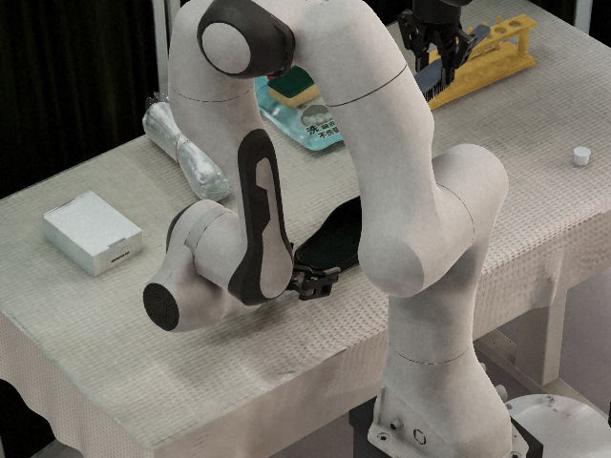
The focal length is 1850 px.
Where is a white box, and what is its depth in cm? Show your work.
Pixel: (94, 252)
Edge pixels: (71, 258), (113, 208)
Size in the image = sqrt((113 - 71)**2 + (258 - 208)**2) = 65 px
True size ~ 10.3 cm
Depth = focal length * true size / size in the image = 1850 * 10.3 / 65 = 293.2 cm
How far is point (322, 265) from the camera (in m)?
2.753
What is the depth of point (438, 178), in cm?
226.7
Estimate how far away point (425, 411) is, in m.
2.385
